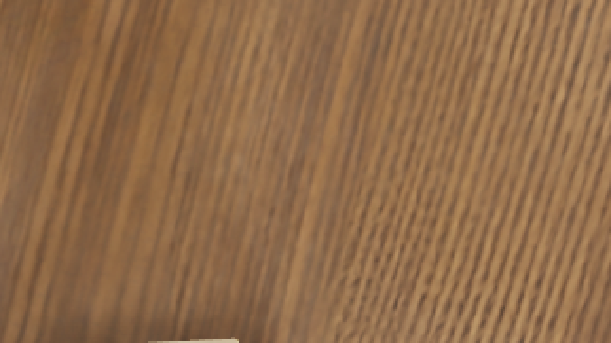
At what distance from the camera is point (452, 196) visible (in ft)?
0.411

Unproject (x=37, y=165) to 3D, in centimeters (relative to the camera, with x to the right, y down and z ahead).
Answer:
(-4.4, -0.1, 10.8)

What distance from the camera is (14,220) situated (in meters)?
0.107

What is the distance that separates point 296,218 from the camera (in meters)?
0.118

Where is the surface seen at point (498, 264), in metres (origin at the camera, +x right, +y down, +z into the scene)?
(0.031, 0.016, 0.126)

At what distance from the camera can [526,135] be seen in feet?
0.423

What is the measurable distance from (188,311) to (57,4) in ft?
0.181

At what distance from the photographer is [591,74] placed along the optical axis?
0.132 metres

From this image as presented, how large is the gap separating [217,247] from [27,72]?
43 mm

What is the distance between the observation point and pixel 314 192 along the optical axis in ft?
0.392

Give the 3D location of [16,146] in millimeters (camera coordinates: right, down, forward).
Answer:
(-47, -4, 108)

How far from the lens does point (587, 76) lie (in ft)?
0.434

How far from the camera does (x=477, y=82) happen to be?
0.128 meters

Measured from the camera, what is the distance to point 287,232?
0.118 meters
